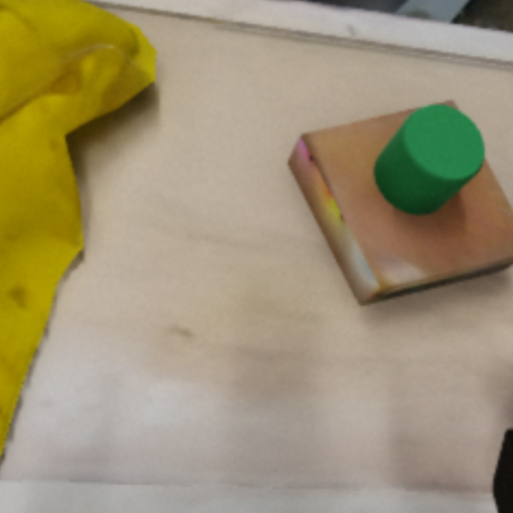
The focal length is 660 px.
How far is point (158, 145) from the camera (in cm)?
24.2
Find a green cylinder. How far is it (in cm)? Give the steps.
Location: (435, 169)
Endpoints: (387, 200), (469, 119)
Apparent size = √((469 − 387)² + (200 − 119)²) = 115 px
True size ≈ 3.7 cm
Depth = focal length × true size / apparent size = 660 × 3.7 / 115 = 21.2 cm
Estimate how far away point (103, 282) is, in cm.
22.0
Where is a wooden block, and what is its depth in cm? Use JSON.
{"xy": [468, 239], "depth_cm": 23.0}
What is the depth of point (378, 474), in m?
0.21
